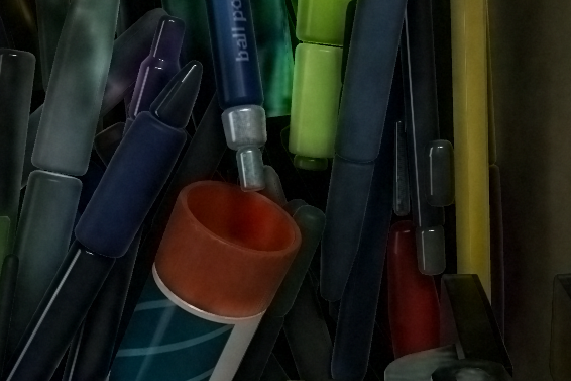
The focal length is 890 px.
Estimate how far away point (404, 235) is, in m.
0.200
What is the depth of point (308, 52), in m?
0.193
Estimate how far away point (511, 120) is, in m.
0.208
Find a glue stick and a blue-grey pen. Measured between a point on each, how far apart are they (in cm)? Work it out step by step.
Glue stick: at (215, 314), depth ≈ 18.1 cm
Blue-grey pen: at (351, 173), depth ≈ 19.0 cm
Difference across the image ≈ 4.0 cm
Depth difference = 19.0 − 18.1 = 0.9 cm
Distance = √(difference across the image² + depth difference²) = √(4.0² + 0.9²) = 4.1 cm
